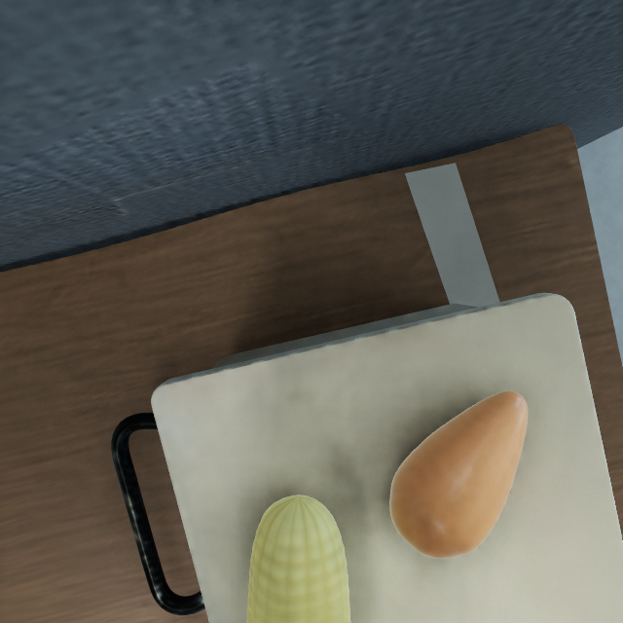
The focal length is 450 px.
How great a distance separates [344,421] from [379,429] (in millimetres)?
13

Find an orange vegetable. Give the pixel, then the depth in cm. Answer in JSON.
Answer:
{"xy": [455, 475], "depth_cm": 12.7}

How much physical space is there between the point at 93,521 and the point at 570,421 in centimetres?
25.7

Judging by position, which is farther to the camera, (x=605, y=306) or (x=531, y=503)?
(x=605, y=306)

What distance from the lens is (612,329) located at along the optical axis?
0.26m

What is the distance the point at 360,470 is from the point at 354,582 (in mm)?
41

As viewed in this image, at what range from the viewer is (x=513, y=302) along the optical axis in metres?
0.15

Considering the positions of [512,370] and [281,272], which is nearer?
[512,370]

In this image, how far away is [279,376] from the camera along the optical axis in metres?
0.15

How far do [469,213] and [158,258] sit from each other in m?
0.18

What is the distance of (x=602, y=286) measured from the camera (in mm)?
254

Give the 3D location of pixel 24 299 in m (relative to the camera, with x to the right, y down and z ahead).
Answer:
(-0.162, -0.007, 0.254)

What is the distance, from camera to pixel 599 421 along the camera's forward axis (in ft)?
0.85

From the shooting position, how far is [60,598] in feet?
0.87

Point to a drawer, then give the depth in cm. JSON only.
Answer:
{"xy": [136, 503], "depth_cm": 22.0}

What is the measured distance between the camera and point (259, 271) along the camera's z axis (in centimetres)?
25.3

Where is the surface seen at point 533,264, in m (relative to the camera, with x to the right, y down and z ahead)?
(0.125, -0.027, 0.253)

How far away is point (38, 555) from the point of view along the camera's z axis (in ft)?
0.87
